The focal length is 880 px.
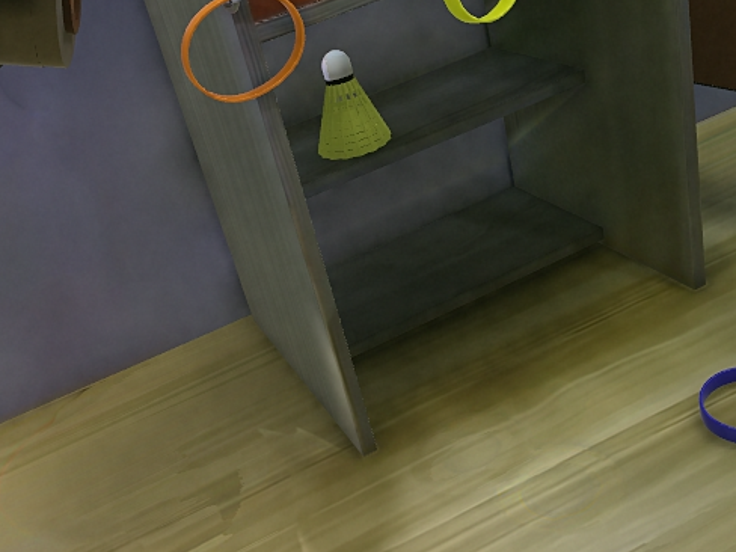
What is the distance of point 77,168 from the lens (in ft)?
2.45

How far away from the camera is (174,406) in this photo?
771 millimetres

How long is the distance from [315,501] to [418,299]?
0.23 metres

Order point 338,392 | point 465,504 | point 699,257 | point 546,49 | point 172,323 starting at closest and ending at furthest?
point 465,504 → point 338,392 → point 699,257 → point 546,49 → point 172,323

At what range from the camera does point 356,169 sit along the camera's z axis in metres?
0.70

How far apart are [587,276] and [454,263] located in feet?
0.40

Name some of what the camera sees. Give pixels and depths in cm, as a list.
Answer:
- orange wristband (272, 85): 50.0 cm

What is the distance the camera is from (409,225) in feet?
3.02

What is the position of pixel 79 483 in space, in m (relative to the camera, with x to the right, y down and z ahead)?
(-0.235, 0.169, 0.706)

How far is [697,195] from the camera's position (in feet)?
2.33

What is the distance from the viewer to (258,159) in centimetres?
57.9

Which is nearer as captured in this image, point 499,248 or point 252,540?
point 252,540

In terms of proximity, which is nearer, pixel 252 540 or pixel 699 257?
pixel 252 540

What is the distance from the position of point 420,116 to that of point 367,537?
1.158 feet

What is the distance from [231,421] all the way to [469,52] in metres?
0.43

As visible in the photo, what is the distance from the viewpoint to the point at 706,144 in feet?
3.21

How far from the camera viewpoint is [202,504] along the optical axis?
651mm

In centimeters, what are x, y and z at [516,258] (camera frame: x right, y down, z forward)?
(13.6, -1.6, 81.9)
